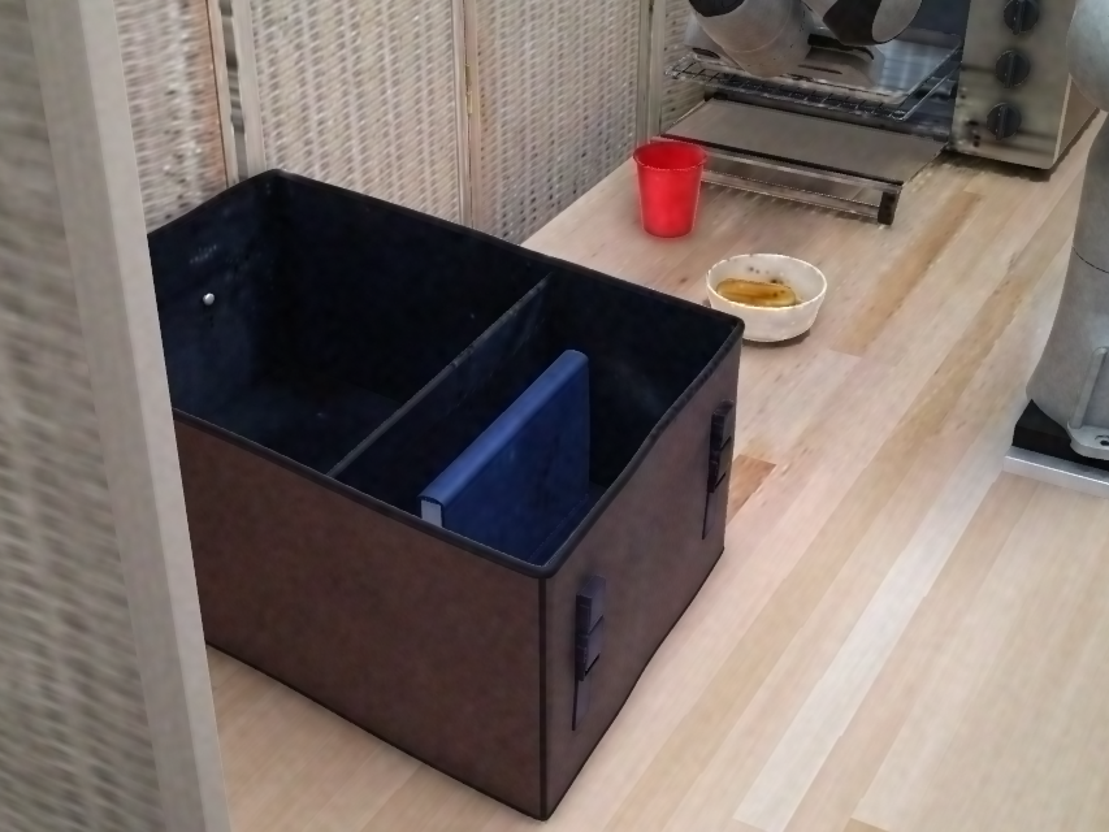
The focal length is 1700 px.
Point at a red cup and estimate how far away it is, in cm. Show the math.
Position in the image: (674, 163)
Edges: (670, 140), (670, 237)
Apparent span = 237 - 140 = 97 px
Physical span ≈ 10.4 cm
Distance from the camera = focal length × physical span / apparent span = 1700 × 10.4 / 97 = 182.3 cm
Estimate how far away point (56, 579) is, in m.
0.615
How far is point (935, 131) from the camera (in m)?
1.897
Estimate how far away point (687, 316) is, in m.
1.226
